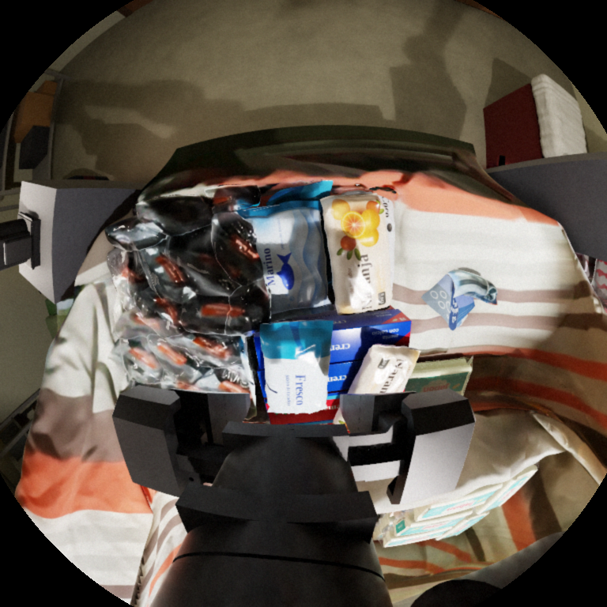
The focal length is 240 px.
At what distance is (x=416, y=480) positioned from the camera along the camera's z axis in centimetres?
8.2

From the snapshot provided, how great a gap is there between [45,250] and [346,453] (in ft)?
1.157

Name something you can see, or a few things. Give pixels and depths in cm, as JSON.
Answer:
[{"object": "cream soap bar", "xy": [360, 258], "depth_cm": 20.3}, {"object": "blue-white soap bar", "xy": [279, 244], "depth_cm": 20.8}, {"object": "wrapped soap bar", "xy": [303, 350], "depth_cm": 18.9}]

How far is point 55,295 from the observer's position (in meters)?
0.182

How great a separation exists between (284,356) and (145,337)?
17.1 centimetres

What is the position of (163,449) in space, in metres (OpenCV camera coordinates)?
(-0.064, 0.067, 0.082)

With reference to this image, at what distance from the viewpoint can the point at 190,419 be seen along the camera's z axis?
109 millimetres

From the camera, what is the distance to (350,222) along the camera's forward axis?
0.633ft

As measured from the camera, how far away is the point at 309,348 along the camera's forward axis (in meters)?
0.190

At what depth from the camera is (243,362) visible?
0.237 metres

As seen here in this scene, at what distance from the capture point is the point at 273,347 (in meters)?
0.189

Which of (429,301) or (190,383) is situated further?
(429,301)

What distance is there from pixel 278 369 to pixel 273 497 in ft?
0.493

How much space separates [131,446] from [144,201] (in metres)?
0.220

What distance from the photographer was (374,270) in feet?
0.682

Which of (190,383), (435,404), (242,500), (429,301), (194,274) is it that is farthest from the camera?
(429,301)

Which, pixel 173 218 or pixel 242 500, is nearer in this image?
pixel 242 500

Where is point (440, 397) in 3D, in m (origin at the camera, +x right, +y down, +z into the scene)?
(0.068, 0.047, 0.099)
